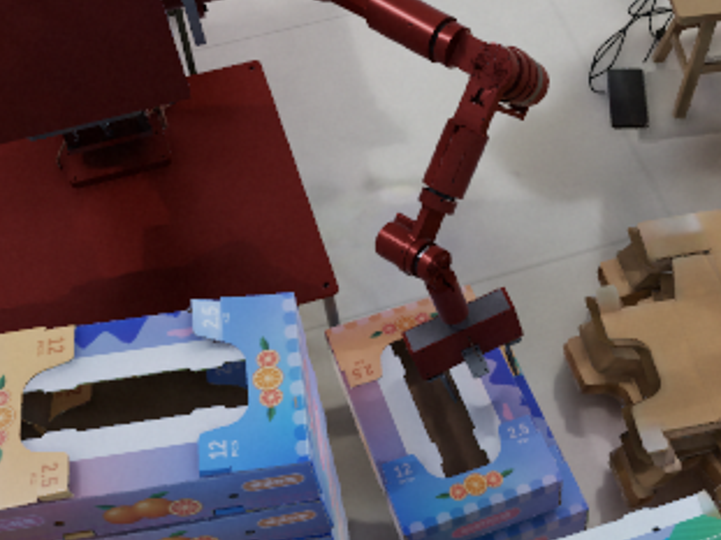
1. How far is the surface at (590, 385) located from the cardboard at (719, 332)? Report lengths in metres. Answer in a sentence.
The direct distance between the surface at (590, 385) and the cardboard at (719, 332) works out to 0.23 metres.
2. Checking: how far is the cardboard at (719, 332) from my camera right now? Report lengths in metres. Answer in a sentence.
The range from the camera to the cardboard at (719, 332) is 1.91 metres.
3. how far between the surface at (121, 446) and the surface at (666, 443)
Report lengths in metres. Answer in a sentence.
The surface at (121, 446) and the surface at (666, 443) are 0.82 metres apart.
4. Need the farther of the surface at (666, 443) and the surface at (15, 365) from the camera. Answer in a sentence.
Of the surface at (666, 443) and the surface at (15, 365), the one with the larger depth is the surface at (666, 443).
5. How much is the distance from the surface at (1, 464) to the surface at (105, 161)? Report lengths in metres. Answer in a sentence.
The distance separating the surface at (1, 464) and the surface at (105, 161) is roughly 0.81 metres.
